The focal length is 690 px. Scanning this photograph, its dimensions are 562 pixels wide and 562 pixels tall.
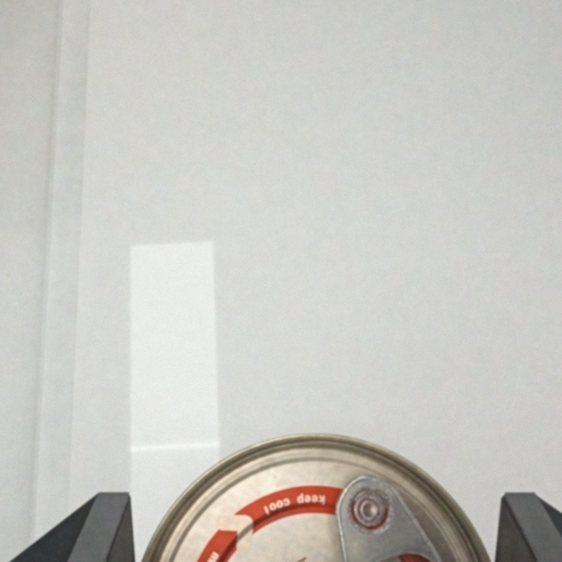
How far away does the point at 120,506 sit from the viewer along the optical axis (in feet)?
0.435

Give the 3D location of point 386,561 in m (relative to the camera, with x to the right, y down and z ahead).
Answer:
(0.022, 0.058, 0.143)

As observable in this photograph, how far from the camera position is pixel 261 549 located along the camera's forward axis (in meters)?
0.144

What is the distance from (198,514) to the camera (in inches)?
5.71

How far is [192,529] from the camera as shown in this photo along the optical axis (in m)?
0.145

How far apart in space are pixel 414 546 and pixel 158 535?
0.053 m

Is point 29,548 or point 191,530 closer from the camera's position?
point 29,548

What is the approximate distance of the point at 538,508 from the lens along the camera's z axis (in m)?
0.131

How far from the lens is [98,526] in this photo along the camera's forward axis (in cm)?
12.7

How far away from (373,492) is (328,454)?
0.47 inches

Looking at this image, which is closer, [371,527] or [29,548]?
[29,548]

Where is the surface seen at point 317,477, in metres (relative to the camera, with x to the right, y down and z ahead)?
(0.008, 0.042, 0.147)

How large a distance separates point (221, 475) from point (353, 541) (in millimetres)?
31

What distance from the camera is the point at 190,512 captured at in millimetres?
145

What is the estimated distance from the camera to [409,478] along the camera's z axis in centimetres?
14.7

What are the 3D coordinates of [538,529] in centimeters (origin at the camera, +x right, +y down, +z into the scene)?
(4.7, 4.5, 12.6)

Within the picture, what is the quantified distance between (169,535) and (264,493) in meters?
0.021

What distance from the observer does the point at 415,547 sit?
0.465 ft

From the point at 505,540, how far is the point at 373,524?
26 millimetres

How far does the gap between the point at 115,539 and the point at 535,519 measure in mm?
77

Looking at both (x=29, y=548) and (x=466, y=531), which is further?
(x=466, y=531)
